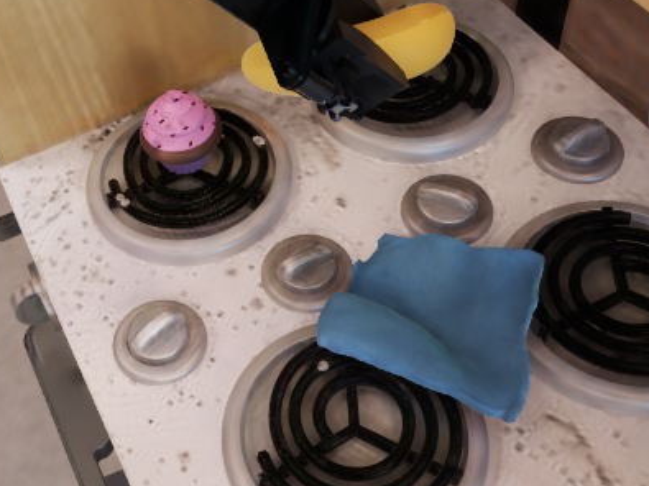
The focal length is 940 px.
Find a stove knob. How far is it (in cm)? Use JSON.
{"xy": [439, 212], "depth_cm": 55.7}
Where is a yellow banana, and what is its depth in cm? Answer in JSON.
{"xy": [414, 46], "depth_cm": 35.9}
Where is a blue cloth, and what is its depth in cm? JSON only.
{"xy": [398, 304], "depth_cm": 52.5}
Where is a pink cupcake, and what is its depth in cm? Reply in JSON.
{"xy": [174, 117], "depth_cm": 55.9}
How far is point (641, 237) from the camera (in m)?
0.520
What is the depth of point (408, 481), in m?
0.447
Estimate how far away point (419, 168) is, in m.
0.595
